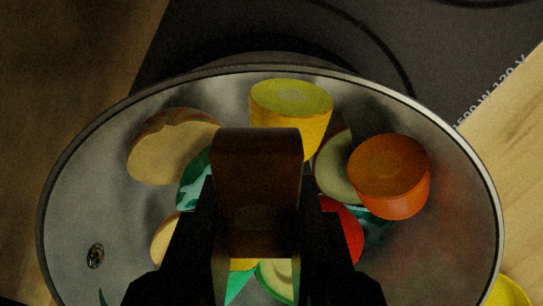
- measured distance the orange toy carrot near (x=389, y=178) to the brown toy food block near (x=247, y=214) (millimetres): 81
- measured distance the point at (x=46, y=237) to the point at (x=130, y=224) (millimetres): 64
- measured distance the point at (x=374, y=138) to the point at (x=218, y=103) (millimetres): 86
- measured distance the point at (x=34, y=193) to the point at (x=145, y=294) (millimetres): 309
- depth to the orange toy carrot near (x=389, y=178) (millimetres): 144
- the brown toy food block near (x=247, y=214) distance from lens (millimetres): 89
